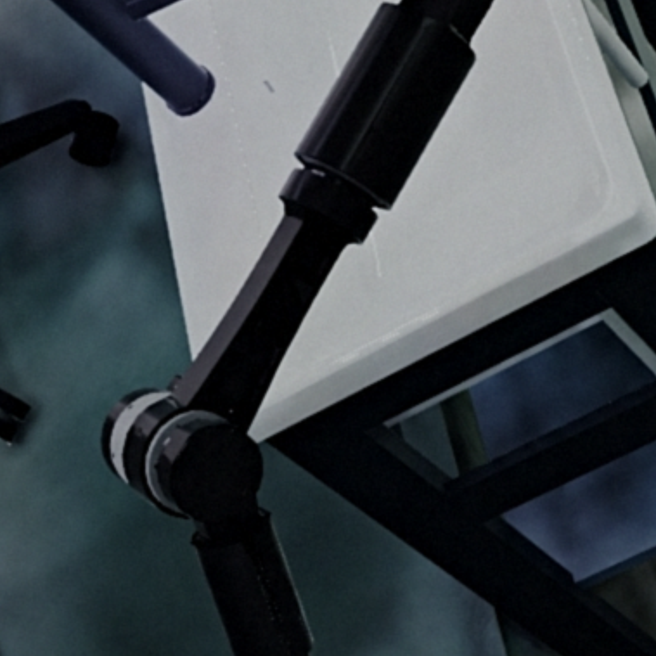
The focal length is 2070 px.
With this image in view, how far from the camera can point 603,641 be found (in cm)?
207.4

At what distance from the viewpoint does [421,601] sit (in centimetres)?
205.9

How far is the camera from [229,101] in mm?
1799

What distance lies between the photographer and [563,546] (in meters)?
2.04

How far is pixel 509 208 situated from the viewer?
1.75 meters

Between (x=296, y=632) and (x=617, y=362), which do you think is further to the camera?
(x=617, y=362)

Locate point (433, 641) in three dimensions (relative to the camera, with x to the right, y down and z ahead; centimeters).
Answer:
(10.4, 30.8, 203.0)

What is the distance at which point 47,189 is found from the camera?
103.94 inches

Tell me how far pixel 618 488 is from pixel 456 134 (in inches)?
16.64

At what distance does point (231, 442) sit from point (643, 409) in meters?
0.68

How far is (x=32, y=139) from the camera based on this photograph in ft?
8.30

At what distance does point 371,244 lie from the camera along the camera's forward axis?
1.81 meters

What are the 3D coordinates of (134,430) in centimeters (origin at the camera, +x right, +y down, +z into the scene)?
(-11.1, 5.8, 117.8)

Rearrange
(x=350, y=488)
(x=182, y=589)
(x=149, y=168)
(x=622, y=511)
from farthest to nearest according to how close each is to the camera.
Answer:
(x=149, y=168)
(x=182, y=589)
(x=622, y=511)
(x=350, y=488)

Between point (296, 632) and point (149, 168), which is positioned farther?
point (149, 168)

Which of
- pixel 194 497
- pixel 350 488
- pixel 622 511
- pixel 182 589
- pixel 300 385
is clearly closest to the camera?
pixel 194 497

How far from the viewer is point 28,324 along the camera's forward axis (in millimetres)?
2546

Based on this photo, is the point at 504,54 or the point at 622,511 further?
the point at 622,511

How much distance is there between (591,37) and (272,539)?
64.5 cm

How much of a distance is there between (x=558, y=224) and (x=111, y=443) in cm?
61.6

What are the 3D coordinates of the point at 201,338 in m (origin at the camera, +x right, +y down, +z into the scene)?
(-0.103, 0.008, 1.690)

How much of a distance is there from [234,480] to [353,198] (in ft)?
0.57

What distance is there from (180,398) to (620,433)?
681mm
